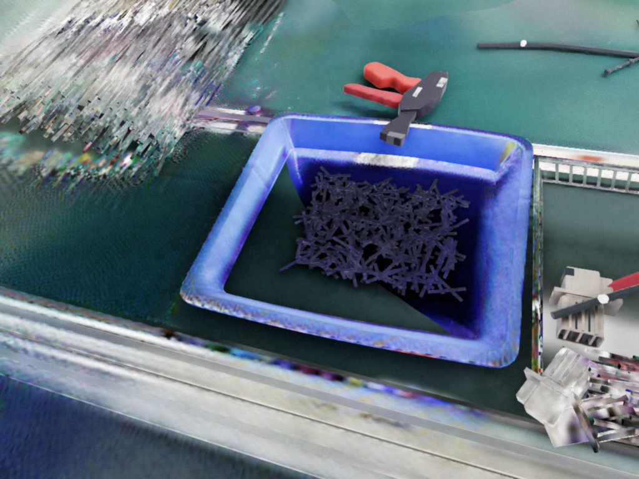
Between point x=409, y=369 and point x=355, y=168, the one that lies farther from the camera is point x=355, y=168.
The depth at point x=376, y=95 is 58.5 cm.
When point x=460, y=325 and point x=175, y=23 are compared by camera distance, the farther is point x=175, y=23.
The depth at point x=290, y=226 is 54.0 cm.
In the real scene, point x=638, y=393 and point x=376, y=95 are separated by 45.8 cm, point to point.
Straight-line distance, point x=175, y=23 to point x=290, y=226: 42.9 cm.
